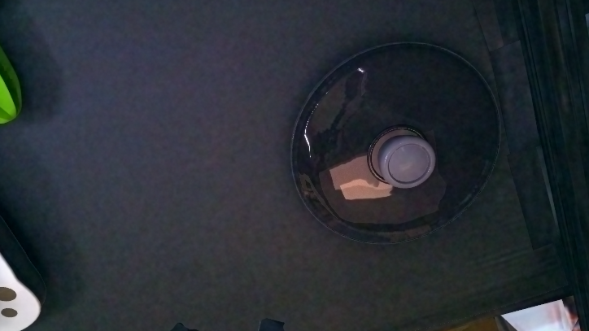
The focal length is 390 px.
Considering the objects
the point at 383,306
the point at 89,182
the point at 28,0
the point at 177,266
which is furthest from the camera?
the point at 383,306

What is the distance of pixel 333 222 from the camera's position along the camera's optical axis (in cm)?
22.7

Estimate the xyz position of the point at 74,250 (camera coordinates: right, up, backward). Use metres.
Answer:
(-0.140, -0.054, -0.230)

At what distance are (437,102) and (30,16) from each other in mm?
214

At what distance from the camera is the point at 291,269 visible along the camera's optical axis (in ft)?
0.818

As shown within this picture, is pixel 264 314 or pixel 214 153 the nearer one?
pixel 214 153

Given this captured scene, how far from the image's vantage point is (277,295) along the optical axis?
0.254 m

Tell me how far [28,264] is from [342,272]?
0.192 metres

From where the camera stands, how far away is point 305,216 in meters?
0.239

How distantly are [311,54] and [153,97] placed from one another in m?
0.089

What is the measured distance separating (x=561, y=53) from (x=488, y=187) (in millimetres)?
80

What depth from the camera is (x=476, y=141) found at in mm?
219

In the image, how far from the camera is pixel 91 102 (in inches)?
8.06

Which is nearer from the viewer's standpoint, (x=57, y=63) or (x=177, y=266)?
(x=57, y=63)

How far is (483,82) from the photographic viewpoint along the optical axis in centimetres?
21.5

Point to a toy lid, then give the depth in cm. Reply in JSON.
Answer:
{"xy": [361, 152], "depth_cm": 21.1}

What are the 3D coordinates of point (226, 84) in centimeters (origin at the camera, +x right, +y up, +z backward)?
(-3.8, 4.4, -21.0)

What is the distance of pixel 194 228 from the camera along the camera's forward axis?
234 mm
